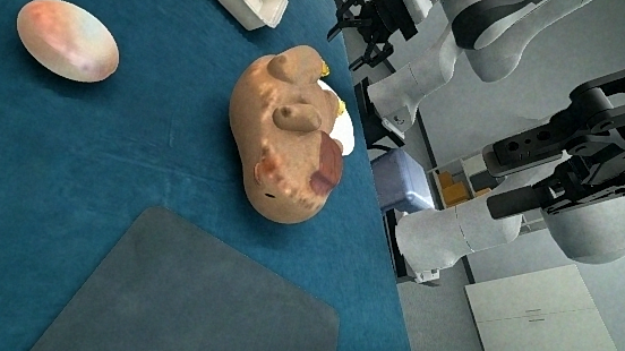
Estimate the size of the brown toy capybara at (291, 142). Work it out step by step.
True size ≈ 19.5 cm
Edges: (271, 54), (308, 218)
Apparent size = √((308 - 271)² + (218 - 54)²) = 168 px
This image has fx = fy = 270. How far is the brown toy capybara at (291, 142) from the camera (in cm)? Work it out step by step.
Distance = focal length · true size / apparent size = 270 · 19.5 / 168 = 31.3 cm
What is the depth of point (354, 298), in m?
0.463
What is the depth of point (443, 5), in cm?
55.6
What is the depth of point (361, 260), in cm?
52.0
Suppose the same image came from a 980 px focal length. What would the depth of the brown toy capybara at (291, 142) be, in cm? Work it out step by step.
Distance = focal length · true size / apparent size = 980 · 19.5 / 168 = 113.8 cm
